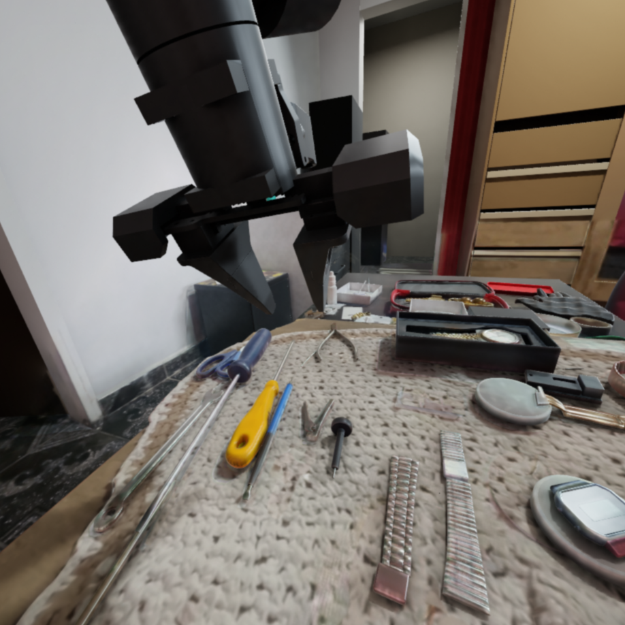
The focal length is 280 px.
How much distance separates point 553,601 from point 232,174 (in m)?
0.253

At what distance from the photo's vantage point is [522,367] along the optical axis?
0.966 feet

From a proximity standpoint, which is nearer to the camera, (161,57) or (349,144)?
(161,57)

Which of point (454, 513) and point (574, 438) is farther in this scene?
point (574, 438)

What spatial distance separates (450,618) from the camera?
132mm

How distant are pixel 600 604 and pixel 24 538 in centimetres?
33.7

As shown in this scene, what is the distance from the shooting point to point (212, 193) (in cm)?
14.4

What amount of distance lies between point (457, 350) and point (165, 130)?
1482 millimetres

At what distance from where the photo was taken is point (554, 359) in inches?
11.08

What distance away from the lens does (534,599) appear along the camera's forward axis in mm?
135

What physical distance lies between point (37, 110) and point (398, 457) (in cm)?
132.7

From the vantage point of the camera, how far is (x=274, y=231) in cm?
154.6

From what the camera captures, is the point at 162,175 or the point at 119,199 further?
the point at 162,175

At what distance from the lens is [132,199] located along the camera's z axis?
1.137 m

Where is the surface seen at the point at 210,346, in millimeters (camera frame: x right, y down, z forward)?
(-566, 191, 1536)

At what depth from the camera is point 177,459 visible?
23.1 centimetres

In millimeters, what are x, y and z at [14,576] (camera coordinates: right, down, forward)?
(-181, 160, 165)
